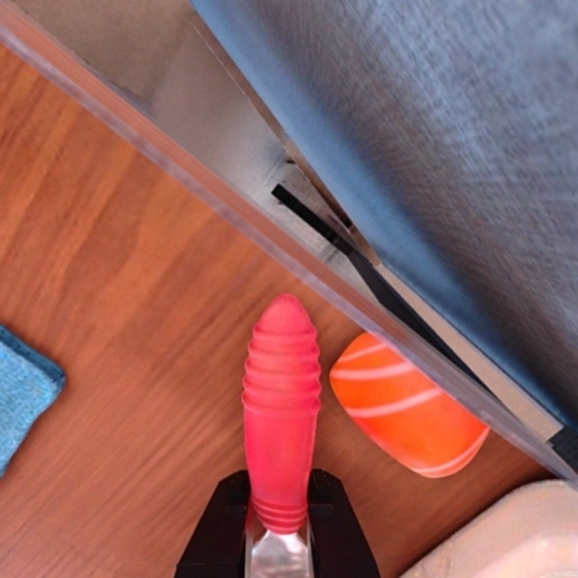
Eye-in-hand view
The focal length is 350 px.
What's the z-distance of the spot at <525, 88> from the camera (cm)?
About 7.6 cm from the camera.
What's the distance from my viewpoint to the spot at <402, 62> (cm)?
Maybe 11.5 cm.
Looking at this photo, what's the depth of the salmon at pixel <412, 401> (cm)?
The depth is 10.6 cm.
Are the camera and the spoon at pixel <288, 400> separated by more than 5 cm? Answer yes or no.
yes
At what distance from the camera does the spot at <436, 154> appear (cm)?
About 14.0 cm from the camera.
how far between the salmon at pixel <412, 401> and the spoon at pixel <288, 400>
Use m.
The distance is about 0.040 m.
